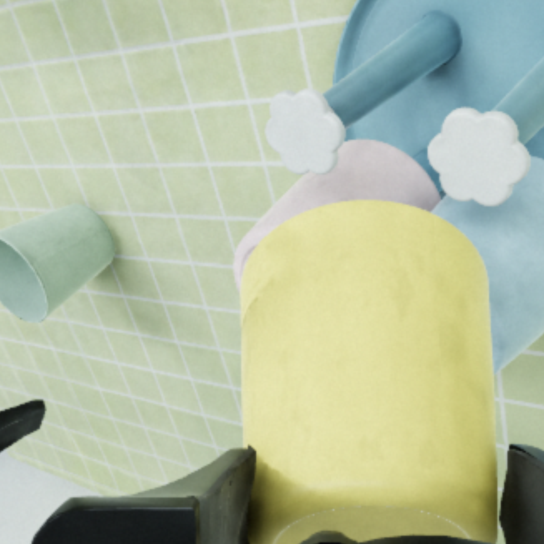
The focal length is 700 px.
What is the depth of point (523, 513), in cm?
15.6
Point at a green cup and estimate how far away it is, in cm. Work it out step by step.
Pixel: (64, 260)
Opposite edges: (20, 223), (76, 290)
Apparent size = √((76 − 20)² + (290 − 223)²) = 87 px
Physical size ≈ 6.5 cm
Depth = focal length × physical size / apparent size = 700 × 6.5 / 87 = 52.3 cm
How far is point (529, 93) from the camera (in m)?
0.247
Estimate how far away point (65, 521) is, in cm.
10.0
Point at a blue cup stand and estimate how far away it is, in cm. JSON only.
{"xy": [511, 9], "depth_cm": 32.1}
